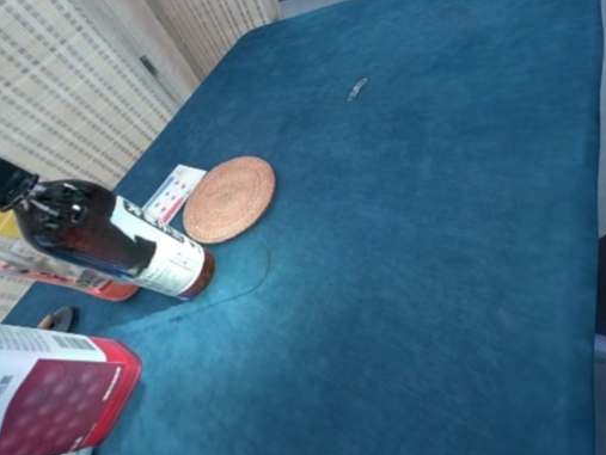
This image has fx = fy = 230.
Estimate the camera's range to the round woven coaster at (231, 191). Estimated at 0.32 m.
Estimate the camera's range to the surface at (65, 377). Estimated at 0.12 m.
Estimate the camera's range to the dark brown bottle at (101, 228). Estimated at 0.15 m.
